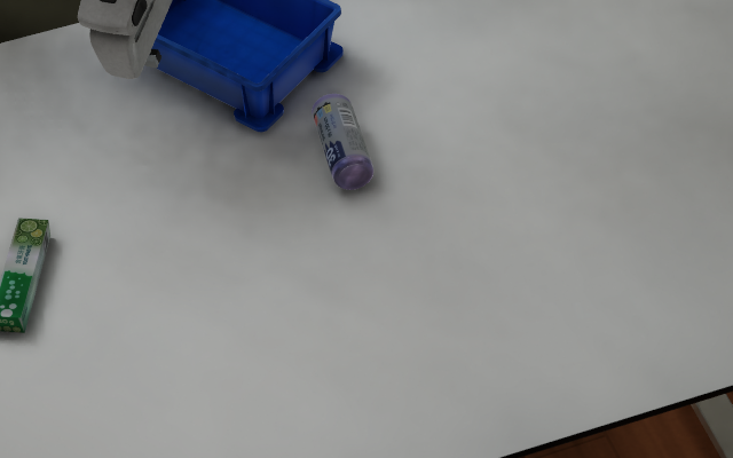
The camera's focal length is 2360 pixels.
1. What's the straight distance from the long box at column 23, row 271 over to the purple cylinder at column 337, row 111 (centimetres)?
Approx. 40 cm.
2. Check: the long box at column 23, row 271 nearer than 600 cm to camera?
Yes.
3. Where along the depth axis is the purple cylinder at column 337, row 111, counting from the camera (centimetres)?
Approx. 267 cm.
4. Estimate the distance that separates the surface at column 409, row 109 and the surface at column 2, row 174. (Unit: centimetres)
Approx. 47 cm.
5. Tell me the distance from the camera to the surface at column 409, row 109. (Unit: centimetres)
Approx. 273 cm.
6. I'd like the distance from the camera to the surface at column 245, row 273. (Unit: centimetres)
Approx. 257 cm.
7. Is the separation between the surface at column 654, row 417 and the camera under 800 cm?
Yes.
